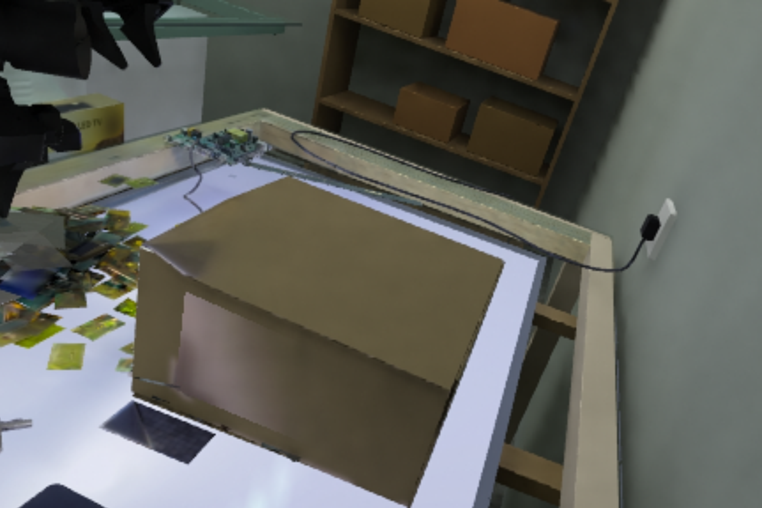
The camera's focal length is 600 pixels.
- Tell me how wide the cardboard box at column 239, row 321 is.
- 28.6 centimetres.
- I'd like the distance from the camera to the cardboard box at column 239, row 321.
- 49.6 centimetres.
